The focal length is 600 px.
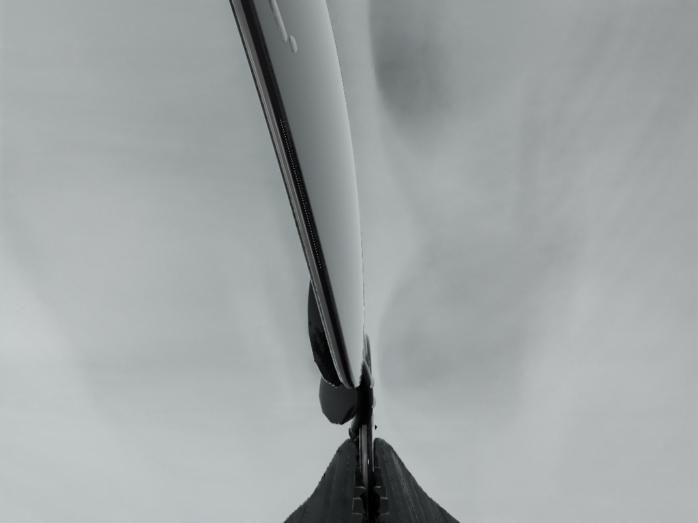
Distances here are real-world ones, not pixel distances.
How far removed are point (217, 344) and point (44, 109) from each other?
0.243 ft

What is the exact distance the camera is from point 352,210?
0.290ft

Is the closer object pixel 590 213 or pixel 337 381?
pixel 337 381

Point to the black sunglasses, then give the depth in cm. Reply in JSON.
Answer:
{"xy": [328, 203], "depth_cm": 6.9}

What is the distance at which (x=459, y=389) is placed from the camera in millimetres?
173

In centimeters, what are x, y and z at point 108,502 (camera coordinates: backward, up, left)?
(-21.9, -8.8, 8.8)

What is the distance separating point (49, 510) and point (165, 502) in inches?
1.84

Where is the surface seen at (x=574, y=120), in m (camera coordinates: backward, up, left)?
(-0.124, 0.029, -0.047)

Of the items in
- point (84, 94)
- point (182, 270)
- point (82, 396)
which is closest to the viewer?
point (84, 94)

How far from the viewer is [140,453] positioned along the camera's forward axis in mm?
200

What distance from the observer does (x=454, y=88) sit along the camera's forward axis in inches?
4.78

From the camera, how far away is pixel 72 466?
8.15 inches

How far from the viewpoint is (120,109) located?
12.9cm

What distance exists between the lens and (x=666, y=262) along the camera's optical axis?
143 mm

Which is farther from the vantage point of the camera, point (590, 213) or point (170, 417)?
point (170, 417)

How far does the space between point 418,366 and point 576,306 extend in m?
0.045

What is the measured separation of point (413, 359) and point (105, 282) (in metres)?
0.085

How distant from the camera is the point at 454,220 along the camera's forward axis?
0.458 feet
